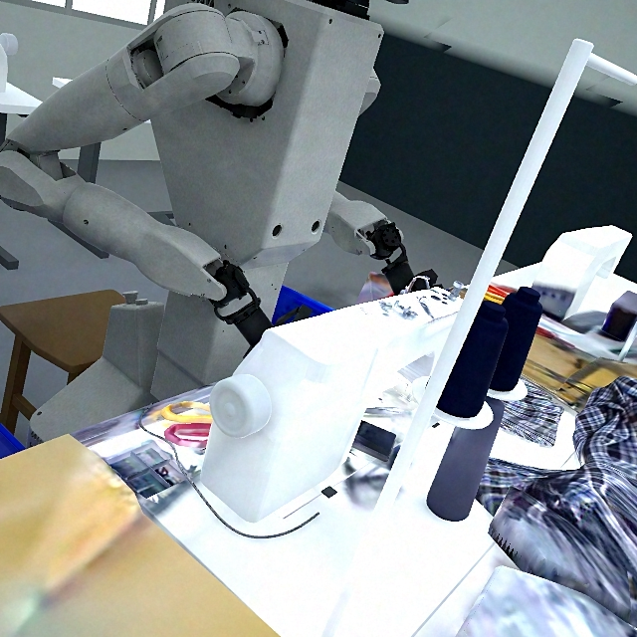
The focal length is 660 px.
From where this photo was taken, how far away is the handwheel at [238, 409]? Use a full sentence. The handwheel at [238, 409] has a depth from the camera of 84.8 centimeters.
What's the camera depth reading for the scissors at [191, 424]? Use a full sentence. Looking through the camera, the scissors at [191, 424] are about 108.1 centimeters away.
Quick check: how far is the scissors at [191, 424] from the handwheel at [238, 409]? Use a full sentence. The scissors at [191, 424] and the handwheel at [238, 409] are 26.2 centimeters apart.
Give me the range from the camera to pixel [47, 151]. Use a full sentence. From where the picture was taken, pixel [47, 151] is about 118.2 centimeters away.
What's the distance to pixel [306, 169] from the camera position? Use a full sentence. By my estimate, pixel [306, 169] is 120.2 centimeters from the camera.
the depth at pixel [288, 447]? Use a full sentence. From where the picture was taken, pixel [288, 447] is about 90.5 centimeters away.
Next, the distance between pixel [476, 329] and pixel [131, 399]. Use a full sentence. The actual distance between pixel [476, 329] and pixel [131, 399] is close to 111.7 centimeters.
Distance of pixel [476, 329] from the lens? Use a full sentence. Along the camera's viewing axis, pixel [476, 329] is 65.8 centimeters out.
